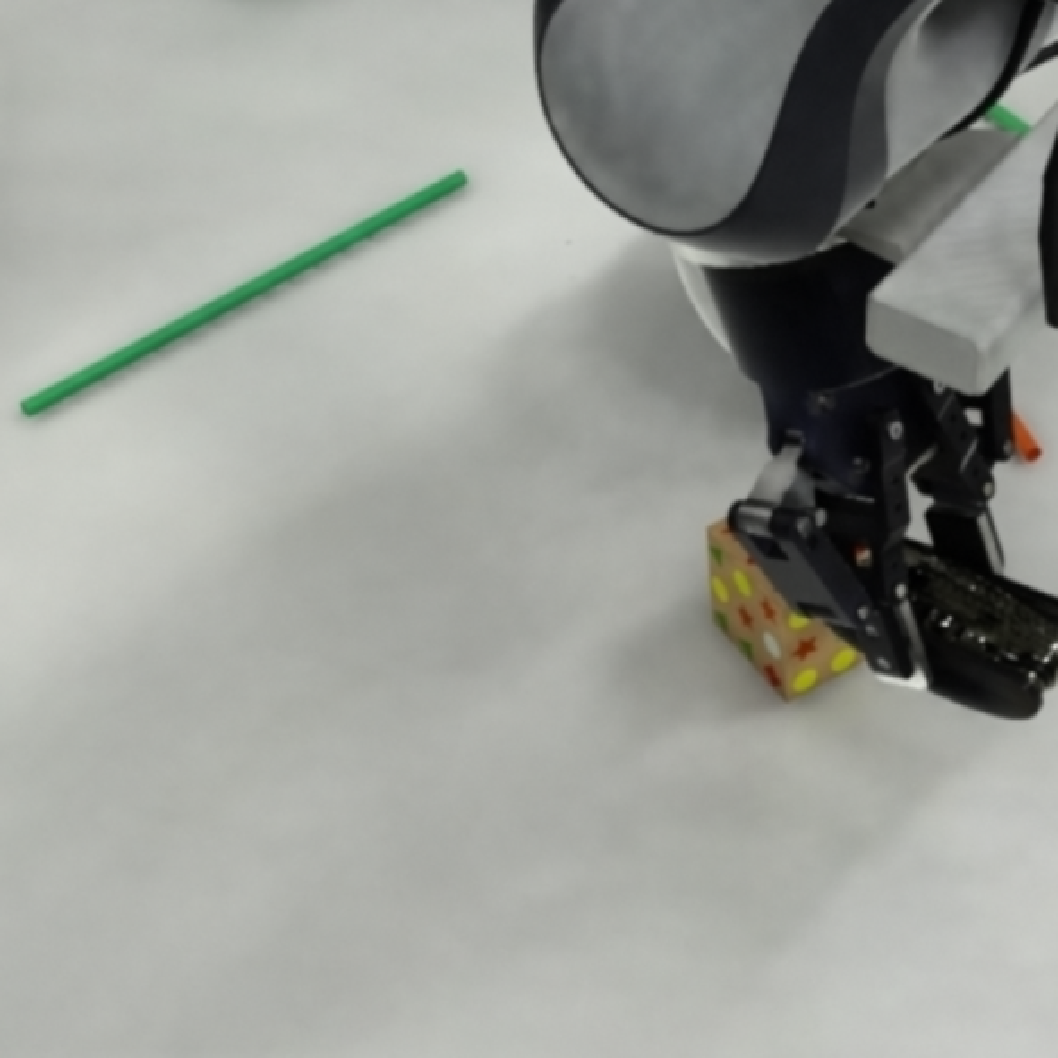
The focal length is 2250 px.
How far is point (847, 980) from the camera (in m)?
0.78
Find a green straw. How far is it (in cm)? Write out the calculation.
Position in the image: (280, 273)
Endpoints: (23, 410), (467, 175)
Apparent span = sqrt((467 - 23)**2 + (410 - 175)**2) = 502 px
True span ~ 24.8 cm
Depth = focal length * true span / apparent span = 2250 * 24.8 / 502 = 111.2 cm
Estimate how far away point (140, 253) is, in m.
1.11
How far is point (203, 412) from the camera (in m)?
1.02
